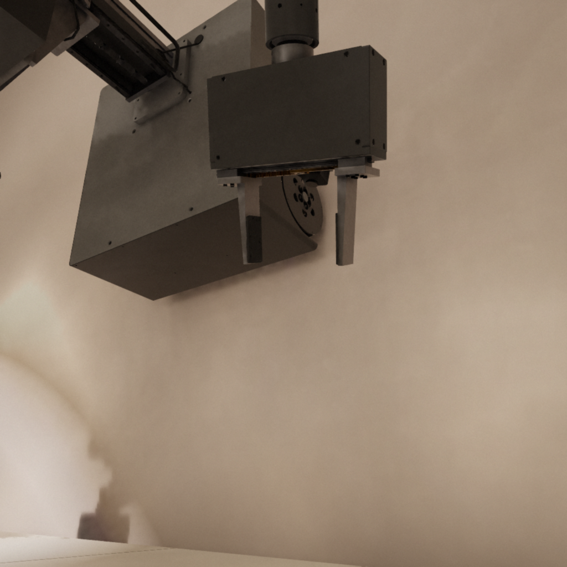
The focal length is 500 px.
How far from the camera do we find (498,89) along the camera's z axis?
3.610 ft

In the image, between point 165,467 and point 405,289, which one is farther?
point 165,467

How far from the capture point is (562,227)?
3.040 feet

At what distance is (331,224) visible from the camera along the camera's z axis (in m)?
1.229

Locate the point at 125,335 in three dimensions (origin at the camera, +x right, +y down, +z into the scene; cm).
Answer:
(-47.7, 15.8, 152.2)

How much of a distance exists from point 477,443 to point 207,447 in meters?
0.622

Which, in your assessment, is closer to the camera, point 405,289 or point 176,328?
point 405,289

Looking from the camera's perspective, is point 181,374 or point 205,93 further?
point 181,374

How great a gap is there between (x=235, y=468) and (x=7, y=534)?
63.2 centimetres

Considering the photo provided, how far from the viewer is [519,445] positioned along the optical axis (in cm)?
84.5

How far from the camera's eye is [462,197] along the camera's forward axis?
106.0 cm

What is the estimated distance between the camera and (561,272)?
90.1cm

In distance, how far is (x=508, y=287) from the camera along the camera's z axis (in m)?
0.944

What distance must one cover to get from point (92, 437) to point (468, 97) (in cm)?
132.9

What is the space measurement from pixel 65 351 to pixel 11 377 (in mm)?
300

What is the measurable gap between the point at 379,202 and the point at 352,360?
375 millimetres

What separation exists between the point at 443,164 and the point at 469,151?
5.8 centimetres

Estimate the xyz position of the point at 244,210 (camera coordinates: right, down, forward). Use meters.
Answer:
(-0.036, -0.068, 0.468)

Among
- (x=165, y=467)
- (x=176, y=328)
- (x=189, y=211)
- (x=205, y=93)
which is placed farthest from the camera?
(x=176, y=328)

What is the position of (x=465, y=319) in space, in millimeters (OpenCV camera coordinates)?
(350, 69, 967)

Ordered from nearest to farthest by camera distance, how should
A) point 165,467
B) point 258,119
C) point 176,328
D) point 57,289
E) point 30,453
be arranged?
1. point 258,119
2. point 165,467
3. point 176,328
4. point 30,453
5. point 57,289

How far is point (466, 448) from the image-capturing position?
2.913ft

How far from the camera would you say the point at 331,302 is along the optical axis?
115.1 cm
